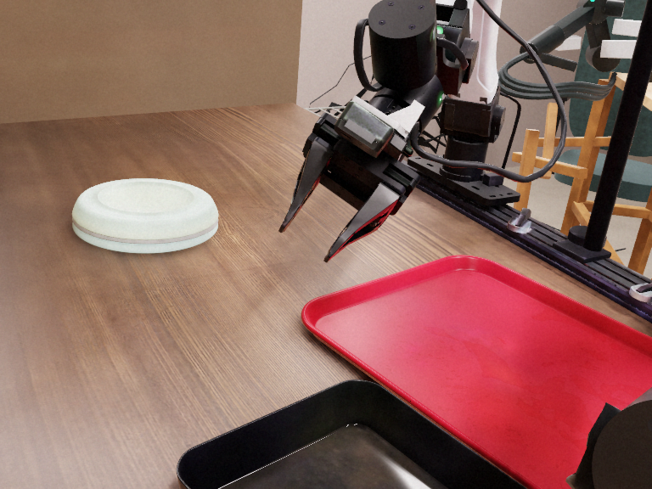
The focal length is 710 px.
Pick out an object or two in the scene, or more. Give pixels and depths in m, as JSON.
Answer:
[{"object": "plate", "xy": [113, 244], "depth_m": 0.844}]

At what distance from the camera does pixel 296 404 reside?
54.2cm

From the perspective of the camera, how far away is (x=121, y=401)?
0.593 metres

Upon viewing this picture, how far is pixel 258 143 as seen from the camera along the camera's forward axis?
1.307 meters

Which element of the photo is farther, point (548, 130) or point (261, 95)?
point (548, 130)

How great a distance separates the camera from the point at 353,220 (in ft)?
1.942

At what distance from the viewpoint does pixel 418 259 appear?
0.909m

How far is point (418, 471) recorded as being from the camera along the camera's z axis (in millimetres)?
542

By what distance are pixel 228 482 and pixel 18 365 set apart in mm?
240

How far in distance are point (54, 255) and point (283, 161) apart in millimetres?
492

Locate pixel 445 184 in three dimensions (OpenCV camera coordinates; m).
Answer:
(0.189, -0.095, 1.125)

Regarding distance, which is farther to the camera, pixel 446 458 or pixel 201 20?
pixel 201 20

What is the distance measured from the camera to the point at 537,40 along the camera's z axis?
1.624 metres

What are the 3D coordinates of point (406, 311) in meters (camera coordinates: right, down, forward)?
(0.088, 0.073, 0.774)

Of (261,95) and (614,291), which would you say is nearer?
(614,291)

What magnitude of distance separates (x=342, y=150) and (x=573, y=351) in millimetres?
334

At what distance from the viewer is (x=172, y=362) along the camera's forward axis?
2.133 feet

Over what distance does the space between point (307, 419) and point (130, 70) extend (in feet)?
3.317
